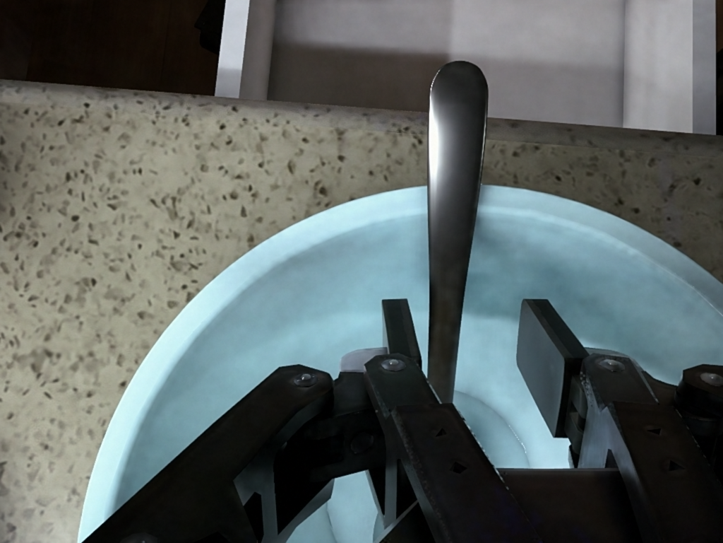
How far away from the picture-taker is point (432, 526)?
0.266 feet

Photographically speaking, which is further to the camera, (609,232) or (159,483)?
(609,232)

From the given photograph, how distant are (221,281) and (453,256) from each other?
0.06 metres

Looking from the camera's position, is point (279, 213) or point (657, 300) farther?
point (279, 213)

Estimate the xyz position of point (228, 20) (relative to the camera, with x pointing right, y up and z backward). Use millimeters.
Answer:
(-68, 128, -300)

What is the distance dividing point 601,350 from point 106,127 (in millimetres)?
200

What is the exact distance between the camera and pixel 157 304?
226mm

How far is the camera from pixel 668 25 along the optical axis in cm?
33.0

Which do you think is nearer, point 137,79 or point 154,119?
point 154,119

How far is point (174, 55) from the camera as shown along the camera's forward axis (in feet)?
3.79

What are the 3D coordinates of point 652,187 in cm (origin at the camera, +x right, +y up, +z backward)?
(11.6, 3.4, -23.6)

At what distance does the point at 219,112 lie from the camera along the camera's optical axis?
0.24 meters

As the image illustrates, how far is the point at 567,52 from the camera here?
38.4 centimetres

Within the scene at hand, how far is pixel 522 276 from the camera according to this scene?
0.588ft

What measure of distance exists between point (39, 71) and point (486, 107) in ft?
4.10

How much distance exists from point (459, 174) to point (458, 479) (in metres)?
0.08

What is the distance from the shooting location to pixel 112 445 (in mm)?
140

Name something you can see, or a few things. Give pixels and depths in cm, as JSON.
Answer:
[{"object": "metal spoon", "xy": [455, 177], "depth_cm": 14.4}]
